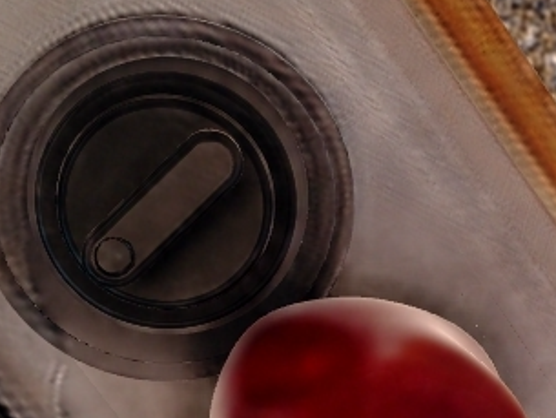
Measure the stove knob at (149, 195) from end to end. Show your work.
Physical size ≈ 3.5 cm
Endpoints: (27, 195), (307, 195)
Size in pixels = 307 - 27 = 280 px
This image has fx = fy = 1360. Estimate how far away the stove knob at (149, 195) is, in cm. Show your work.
Distance = focal length * physical size / size in pixels = 1360 * 3.5 / 280 = 17.0 cm
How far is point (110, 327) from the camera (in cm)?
18.2
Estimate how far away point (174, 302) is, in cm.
17.1
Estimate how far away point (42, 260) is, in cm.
18.0
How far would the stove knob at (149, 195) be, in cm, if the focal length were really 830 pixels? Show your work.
Distance = focal length * physical size / size in pixels = 830 * 3.5 / 280 = 10.4 cm
